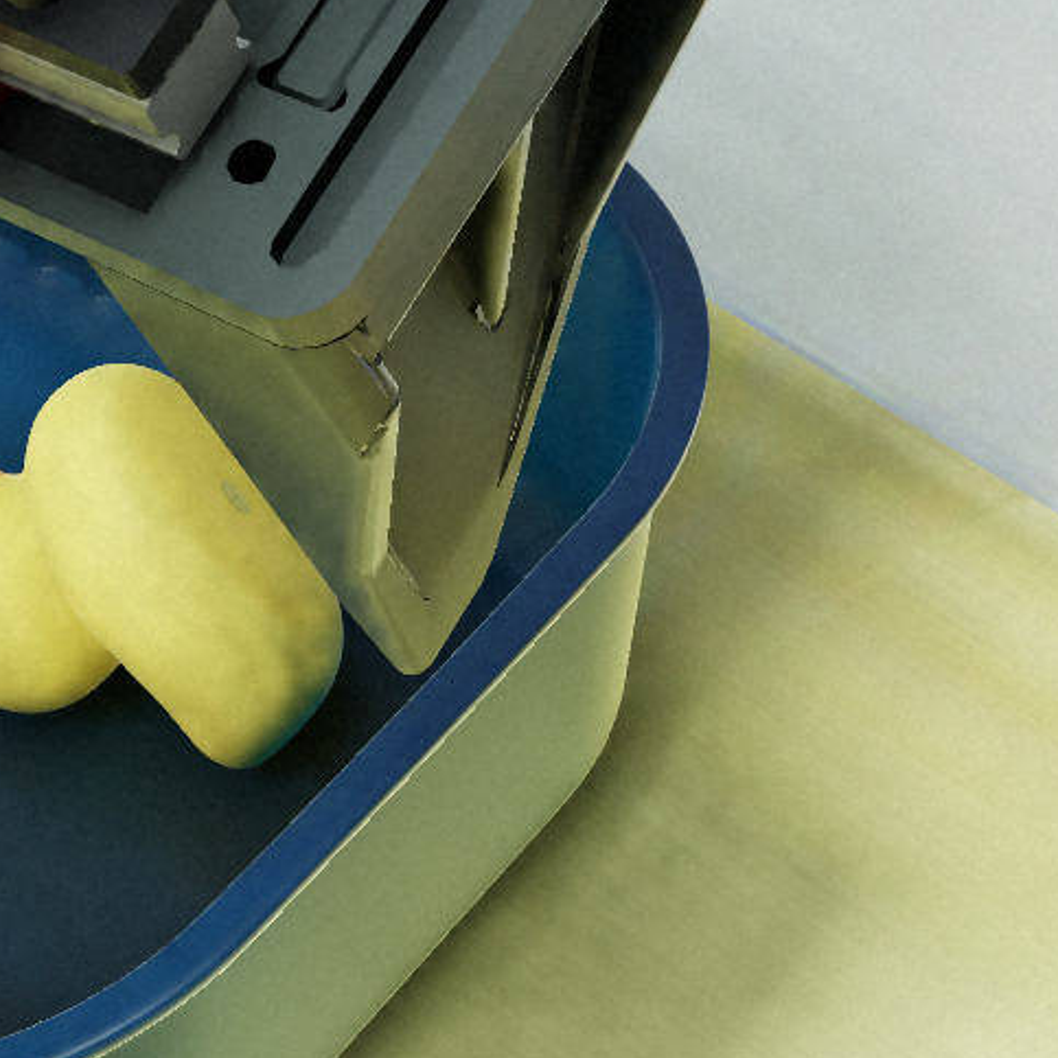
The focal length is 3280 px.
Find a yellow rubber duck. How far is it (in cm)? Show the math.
Location: (25, 592)
Edges: (22, 470), (241, 768)
Span in pixels = √((241 - 22)² + (768 - 470)²) = 370 px
Physical span ≈ 4.3 cm
Distance = focal length · physical span / span in pixels = 3280 · 4.3 / 370 = 38.1 cm
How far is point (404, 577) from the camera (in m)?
0.27
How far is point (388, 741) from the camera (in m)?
0.32
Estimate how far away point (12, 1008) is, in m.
0.37
